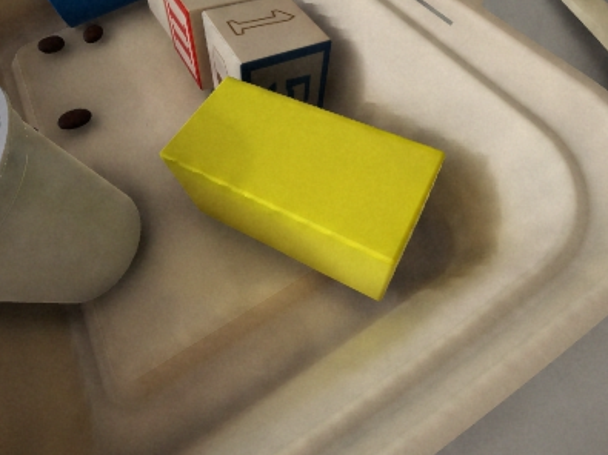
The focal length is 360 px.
[request] Check whether the width of the yellow block at column 256, row 154 is under 2.6 centimeters. (yes/no)
[reply] no
